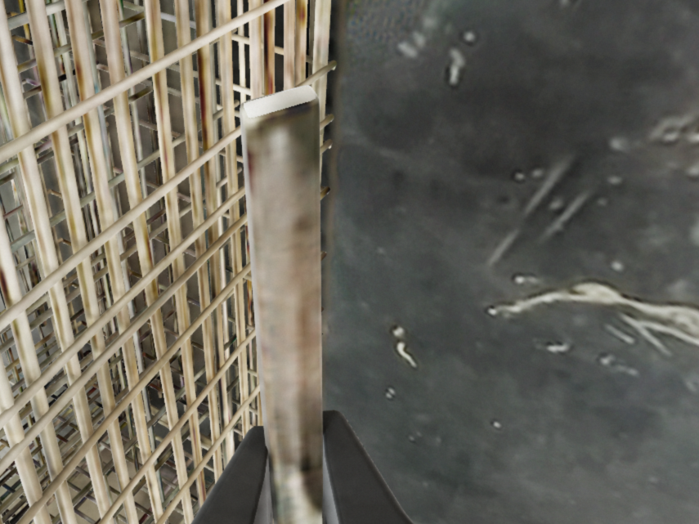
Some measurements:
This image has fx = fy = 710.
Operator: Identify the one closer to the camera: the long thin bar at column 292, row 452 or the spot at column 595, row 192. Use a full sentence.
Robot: Of the long thin bar at column 292, row 452 and the spot at column 595, row 192, the shallower in depth is the long thin bar at column 292, row 452.
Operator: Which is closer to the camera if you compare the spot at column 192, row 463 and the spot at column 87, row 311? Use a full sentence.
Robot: Out of the spot at column 192, row 463 and the spot at column 87, row 311, closest to the camera is the spot at column 87, row 311.
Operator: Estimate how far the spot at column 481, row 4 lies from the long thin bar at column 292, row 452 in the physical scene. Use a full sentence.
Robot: The spot at column 481, row 4 lies at a distance from the long thin bar at column 292, row 452 of about 11.3 cm.
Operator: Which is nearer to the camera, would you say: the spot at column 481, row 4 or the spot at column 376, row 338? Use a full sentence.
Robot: Of the spot at column 481, row 4 and the spot at column 376, row 338, nearest the camera position is the spot at column 481, row 4.
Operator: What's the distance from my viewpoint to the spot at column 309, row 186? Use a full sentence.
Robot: Measured from the camera, the spot at column 309, row 186 is 7.2 cm away.
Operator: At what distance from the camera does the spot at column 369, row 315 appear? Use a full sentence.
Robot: The depth of the spot at column 369, row 315 is 23.6 cm.
